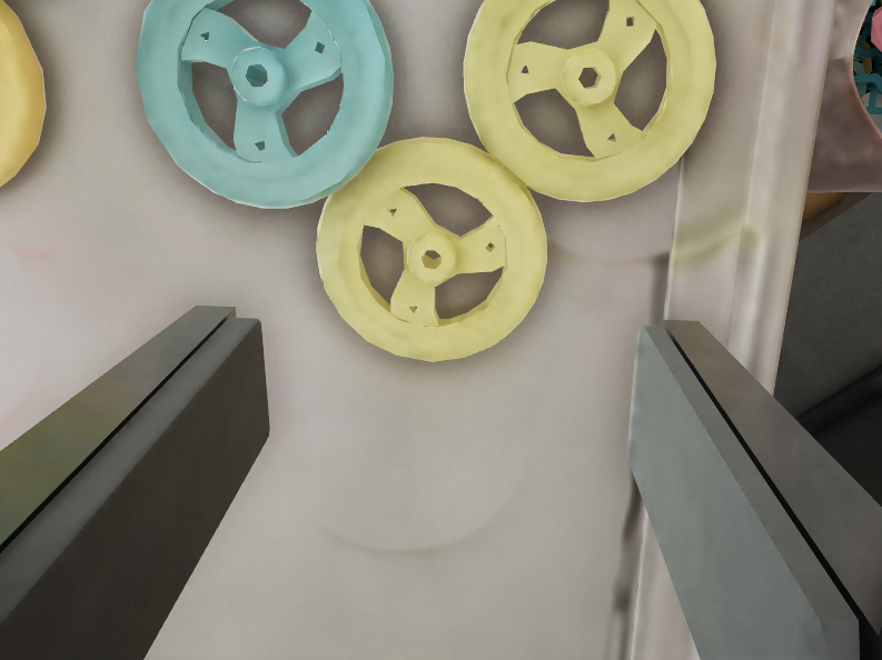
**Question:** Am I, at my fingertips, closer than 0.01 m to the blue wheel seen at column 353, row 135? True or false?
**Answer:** False

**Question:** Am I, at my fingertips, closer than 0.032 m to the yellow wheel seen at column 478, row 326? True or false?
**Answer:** True

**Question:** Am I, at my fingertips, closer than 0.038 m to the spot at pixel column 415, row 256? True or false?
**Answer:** True

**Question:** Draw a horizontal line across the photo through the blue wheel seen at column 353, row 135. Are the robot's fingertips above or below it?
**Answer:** Below

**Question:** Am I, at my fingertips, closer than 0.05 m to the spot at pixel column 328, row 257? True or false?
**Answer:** True

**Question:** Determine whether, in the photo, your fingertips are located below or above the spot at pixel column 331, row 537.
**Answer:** Above

